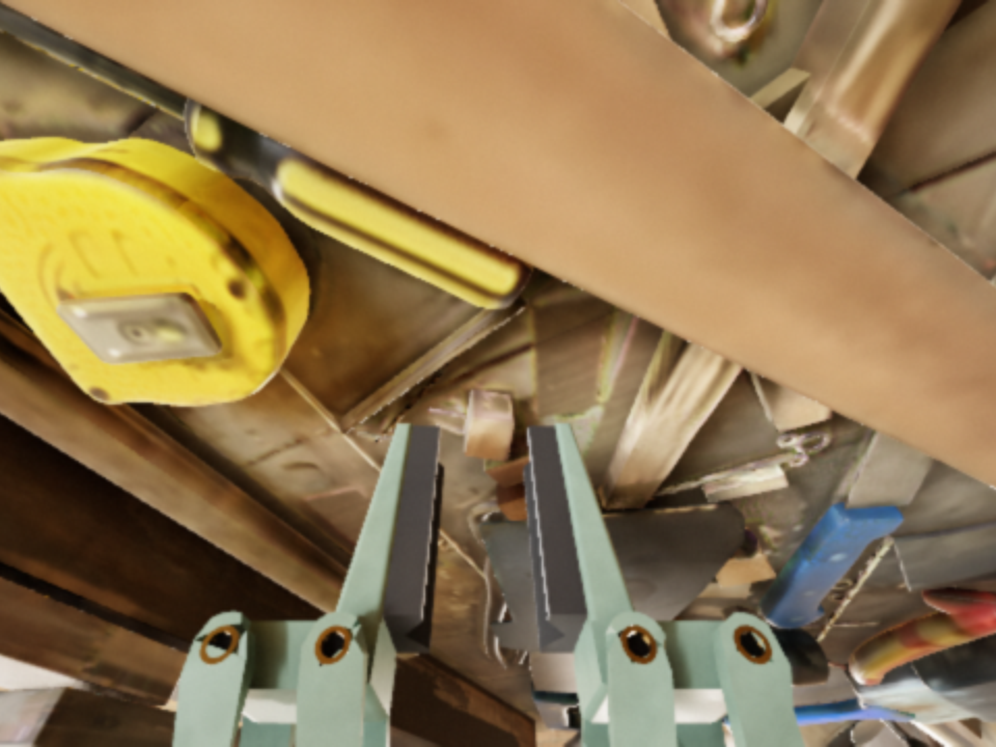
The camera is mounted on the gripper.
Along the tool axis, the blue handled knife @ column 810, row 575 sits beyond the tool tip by eleven millimetres.
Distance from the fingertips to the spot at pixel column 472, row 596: one hundred fifty-three millimetres.
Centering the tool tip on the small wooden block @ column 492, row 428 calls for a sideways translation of three millimetres right.
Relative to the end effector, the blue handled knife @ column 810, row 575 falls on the right.
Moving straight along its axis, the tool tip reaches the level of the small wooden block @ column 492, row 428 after ten millimetres.
